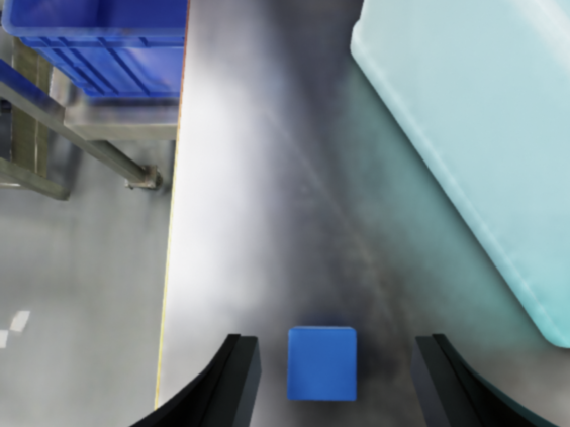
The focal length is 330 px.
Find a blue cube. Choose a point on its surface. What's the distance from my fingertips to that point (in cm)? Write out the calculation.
Where the fingertips would meet: pixel (335, 341), depth ≈ 15.5 cm
Blue cube: pixel (310, 361), depth ≈ 16.1 cm
Forward = object depth − fingertip depth = 16.1 − 15.5 = 0.6 cm
Right of the fingertips ≈ -1.2 cm
Down from the fingertips ≈ 1.1 cm
Distance = √(forward² + right² + down²) = √(0.6² + (-1.2)² + 1.1²) = 1.7 cm
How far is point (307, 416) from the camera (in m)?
0.190
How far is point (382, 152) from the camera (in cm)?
21.4
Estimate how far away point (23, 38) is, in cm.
53.1
